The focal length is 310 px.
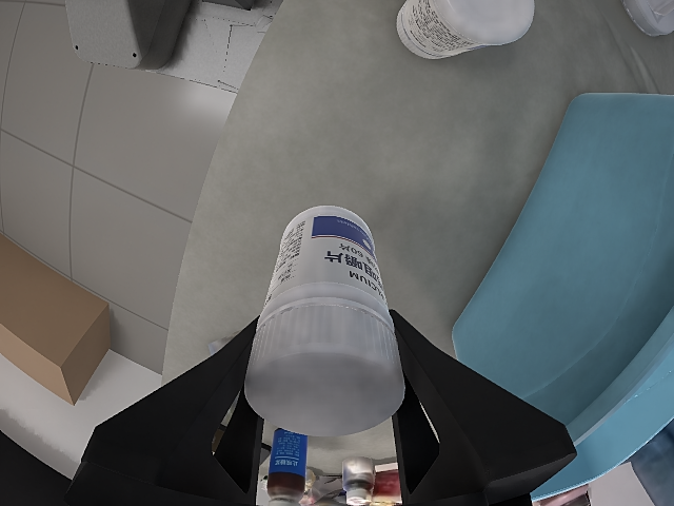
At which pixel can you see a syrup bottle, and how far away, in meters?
(286, 474), 0.296 meters

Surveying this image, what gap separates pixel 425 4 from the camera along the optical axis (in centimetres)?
9.9

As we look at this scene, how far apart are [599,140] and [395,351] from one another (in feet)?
0.60

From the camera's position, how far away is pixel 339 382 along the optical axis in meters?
0.07

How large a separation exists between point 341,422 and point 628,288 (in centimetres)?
14.1

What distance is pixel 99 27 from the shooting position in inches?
14.33

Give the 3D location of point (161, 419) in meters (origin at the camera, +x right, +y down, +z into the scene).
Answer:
(-0.033, 0.032, 0.047)

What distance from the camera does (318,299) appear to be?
0.262 ft

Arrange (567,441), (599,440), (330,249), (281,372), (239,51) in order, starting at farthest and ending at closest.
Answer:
(239,51)
(599,440)
(330,249)
(281,372)
(567,441)

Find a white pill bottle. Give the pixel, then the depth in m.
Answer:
(347, 275), 0.092 m

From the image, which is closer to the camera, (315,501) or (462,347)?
(462,347)

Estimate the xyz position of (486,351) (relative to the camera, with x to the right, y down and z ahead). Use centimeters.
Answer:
(11.0, 7.3, 20.4)

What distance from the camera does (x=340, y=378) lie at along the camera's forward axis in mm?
70

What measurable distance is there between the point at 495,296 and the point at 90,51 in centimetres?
81.6

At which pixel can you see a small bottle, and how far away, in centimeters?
(359, 468), 39.1 centimeters

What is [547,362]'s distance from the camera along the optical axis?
0.14 meters

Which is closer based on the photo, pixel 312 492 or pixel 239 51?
pixel 312 492

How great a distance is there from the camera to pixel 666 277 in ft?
0.26

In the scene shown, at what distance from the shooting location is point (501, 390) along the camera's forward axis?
5.3 centimetres
